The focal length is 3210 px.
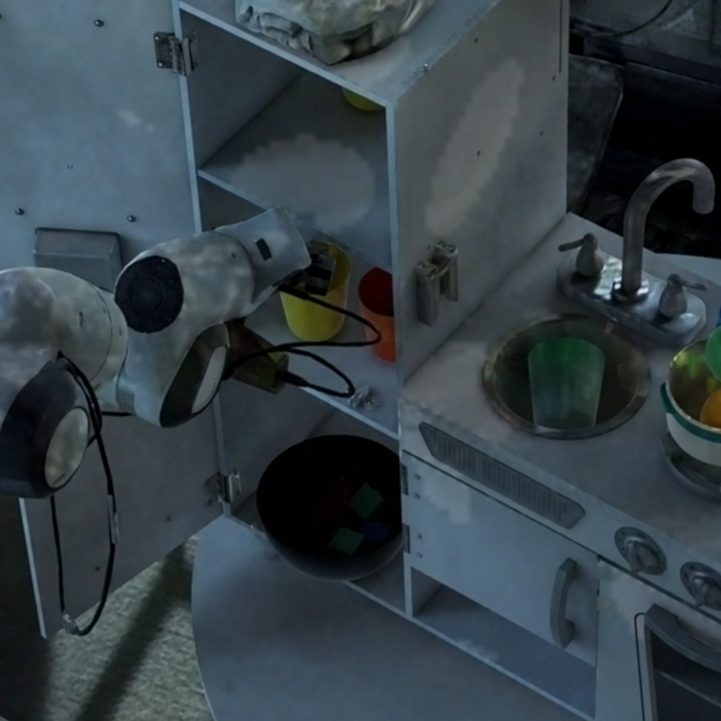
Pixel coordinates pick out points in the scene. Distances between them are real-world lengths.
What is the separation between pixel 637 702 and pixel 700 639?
0.17 meters

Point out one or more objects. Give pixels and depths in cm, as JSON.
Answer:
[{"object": "green block", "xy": [362, 502], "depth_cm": 349.9}, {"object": "green cup", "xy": [553, 375], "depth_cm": 314.5}]

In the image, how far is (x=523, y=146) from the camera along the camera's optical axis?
314.7 cm

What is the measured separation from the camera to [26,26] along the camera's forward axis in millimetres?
3043

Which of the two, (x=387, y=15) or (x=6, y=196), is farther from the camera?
(x=6, y=196)

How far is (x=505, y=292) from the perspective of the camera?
3.23 meters

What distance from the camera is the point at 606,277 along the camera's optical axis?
126.87 inches

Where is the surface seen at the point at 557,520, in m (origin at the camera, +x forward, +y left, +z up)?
(3.124, -0.192, -0.156)

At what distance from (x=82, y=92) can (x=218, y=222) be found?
0.707ft

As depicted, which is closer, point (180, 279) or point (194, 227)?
point (180, 279)

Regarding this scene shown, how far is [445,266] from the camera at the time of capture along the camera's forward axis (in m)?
3.08

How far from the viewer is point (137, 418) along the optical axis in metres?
3.33

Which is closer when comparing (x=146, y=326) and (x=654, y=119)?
(x=146, y=326)

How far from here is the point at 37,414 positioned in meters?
2.59

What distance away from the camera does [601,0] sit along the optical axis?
4.82 metres

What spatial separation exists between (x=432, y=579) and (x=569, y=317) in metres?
0.38

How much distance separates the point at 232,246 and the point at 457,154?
0.756 ft

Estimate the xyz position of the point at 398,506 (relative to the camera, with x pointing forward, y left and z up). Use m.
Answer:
(3.512, -0.042, -0.160)
